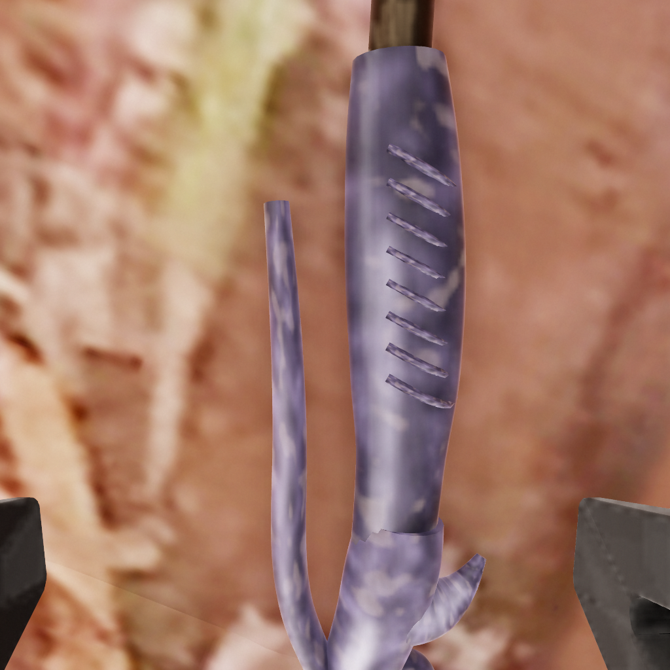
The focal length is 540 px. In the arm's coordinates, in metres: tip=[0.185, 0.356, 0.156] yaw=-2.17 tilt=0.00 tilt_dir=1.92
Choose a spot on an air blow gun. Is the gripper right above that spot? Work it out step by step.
Air blow gun: pixel (392, 298)
Where the gripper would land: (322, 396)
Gap right in the image ≈ 0.017 m
Gap up in the image ≈ 0.030 m
Image right, in the arm's axes = (cos(yaw), sin(yaw)) = (cos(-2.17), sin(-2.17)) = (-0.564, -0.826)
Image up, in the arm's axes = (-sin(yaw), cos(yaw)) = (0.826, -0.564)
Move = gap right * image right + gap up * image up = 0.017 * (-0.564, -0.826) + 0.030 * (0.826, -0.564) = (0.015, -0.031) m
Goal = tip + move = (0.185, 0.356) + (0.015, -0.031) = (0.200, 0.325) m
Distance to move = sqrt(0.015^2 + (-0.031)^2) = 0.034 m
Lined up (within 0.02 m)? 0.034 >= 0.02, so no
